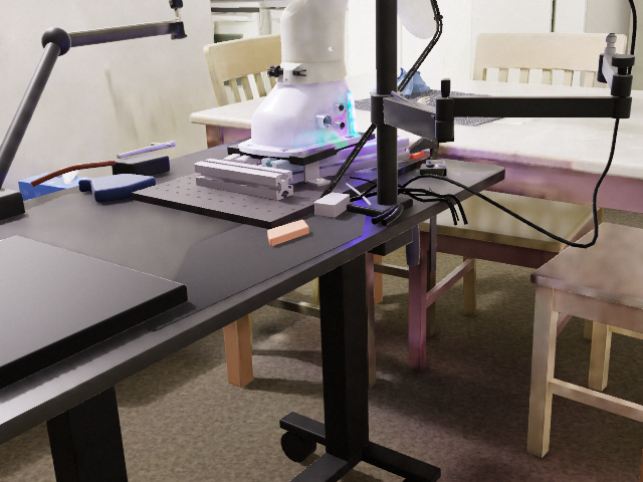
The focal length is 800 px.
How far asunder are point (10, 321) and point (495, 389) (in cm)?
154.5

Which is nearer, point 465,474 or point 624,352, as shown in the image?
point 465,474

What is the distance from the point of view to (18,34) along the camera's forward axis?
8.062ft

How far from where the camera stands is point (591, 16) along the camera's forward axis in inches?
129.59

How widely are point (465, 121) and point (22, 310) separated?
1.12m

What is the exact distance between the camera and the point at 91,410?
1099 millimetres

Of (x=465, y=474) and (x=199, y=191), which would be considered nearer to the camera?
(x=199, y=191)

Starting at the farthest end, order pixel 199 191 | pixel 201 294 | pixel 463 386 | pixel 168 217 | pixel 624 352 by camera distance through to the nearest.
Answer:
pixel 624 352
pixel 463 386
pixel 199 191
pixel 168 217
pixel 201 294

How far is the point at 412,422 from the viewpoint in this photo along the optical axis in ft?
6.53

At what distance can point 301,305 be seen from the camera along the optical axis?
220.0 cm

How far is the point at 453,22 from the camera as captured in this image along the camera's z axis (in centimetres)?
358.6

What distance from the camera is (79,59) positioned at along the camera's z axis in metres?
2.64

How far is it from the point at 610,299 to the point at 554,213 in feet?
1.71

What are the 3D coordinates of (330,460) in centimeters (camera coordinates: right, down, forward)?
(1.8, 46.2, 168.1)

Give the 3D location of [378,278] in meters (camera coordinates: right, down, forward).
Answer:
(0.188, 0.125, 2.648)

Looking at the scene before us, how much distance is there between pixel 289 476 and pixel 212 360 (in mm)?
619

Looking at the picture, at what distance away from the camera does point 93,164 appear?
1.42m

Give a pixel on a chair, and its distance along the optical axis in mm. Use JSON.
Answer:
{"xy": [615, 272], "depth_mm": 1680}
